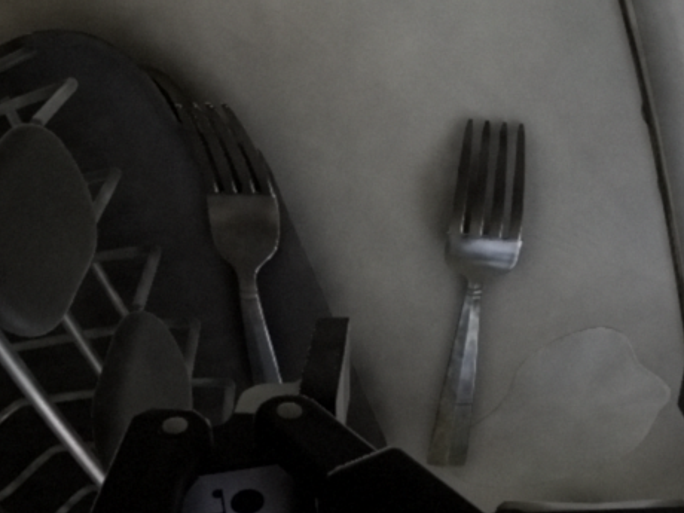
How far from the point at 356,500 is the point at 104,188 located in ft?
0.451

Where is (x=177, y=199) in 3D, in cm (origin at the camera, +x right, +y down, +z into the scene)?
(-6.0, -2.1, 25.2)

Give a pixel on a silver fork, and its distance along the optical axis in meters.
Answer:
(458, 388), 0.313 meters

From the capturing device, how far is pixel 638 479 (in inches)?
13.47

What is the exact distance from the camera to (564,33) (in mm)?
220

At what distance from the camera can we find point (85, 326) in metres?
0.295

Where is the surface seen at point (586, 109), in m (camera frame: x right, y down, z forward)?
(0.085, -0.052, 0.234)

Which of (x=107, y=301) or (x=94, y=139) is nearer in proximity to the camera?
(x=94, y=139)

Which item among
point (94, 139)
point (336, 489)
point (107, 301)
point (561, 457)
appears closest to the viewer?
point (336, 489)

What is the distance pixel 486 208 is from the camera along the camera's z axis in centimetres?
26.3

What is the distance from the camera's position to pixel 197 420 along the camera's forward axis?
0.111 metres

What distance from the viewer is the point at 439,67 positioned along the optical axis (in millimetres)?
234

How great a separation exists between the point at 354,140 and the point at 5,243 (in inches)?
5.71

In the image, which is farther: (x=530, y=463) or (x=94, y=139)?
(x=530, y=463)

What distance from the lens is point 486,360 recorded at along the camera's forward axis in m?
0.306

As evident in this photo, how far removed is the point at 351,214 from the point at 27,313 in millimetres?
154

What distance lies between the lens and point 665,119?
0.221 meters

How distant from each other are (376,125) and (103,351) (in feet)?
0.518
